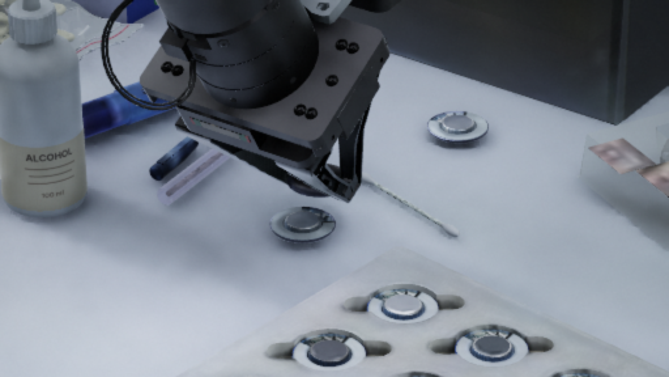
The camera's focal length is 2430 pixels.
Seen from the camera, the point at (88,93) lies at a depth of one hundred thirty-one centimetres.
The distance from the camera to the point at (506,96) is one hundred thirty-one centimetres.
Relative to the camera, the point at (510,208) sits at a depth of one hundred twenty-one centimetres.
